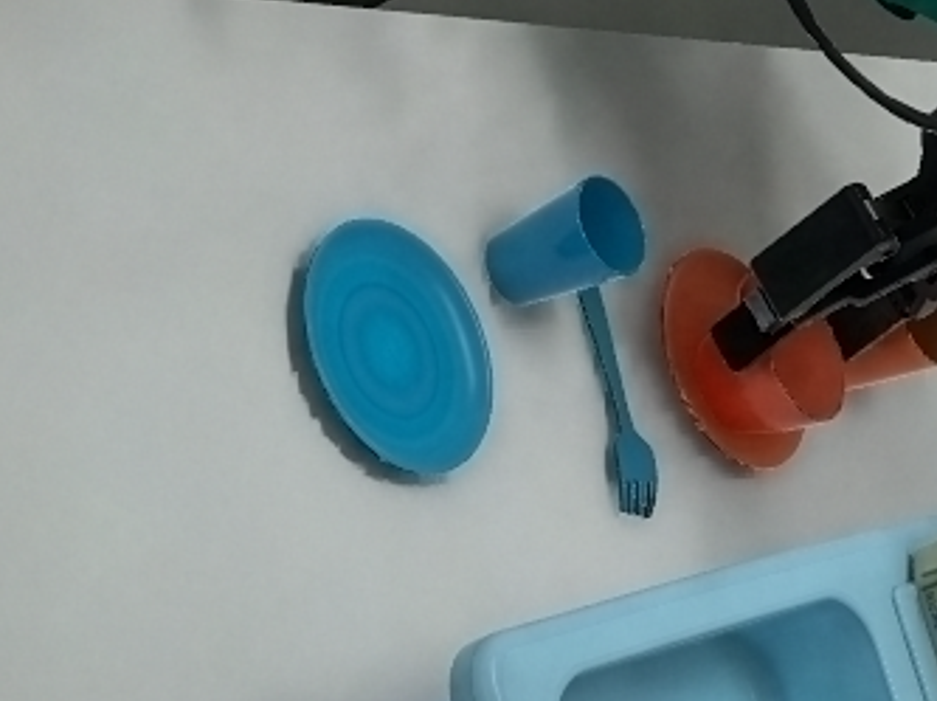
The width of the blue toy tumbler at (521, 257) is 4 cm.
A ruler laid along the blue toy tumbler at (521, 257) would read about 6 cm.
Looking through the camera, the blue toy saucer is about 116 cm away.
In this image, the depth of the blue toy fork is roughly 125 cm.
